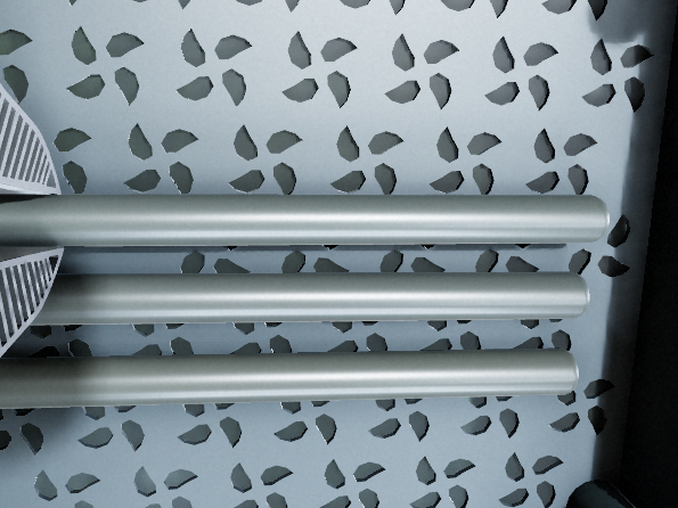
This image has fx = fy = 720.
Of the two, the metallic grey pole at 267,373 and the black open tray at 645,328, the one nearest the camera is the metallic grey pole.
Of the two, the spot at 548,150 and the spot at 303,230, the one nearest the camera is the spot at 303,230.
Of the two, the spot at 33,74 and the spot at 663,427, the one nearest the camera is the spot at 33,74.
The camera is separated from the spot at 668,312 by 21.6 centimeters.
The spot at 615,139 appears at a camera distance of 21.3 centimeters.
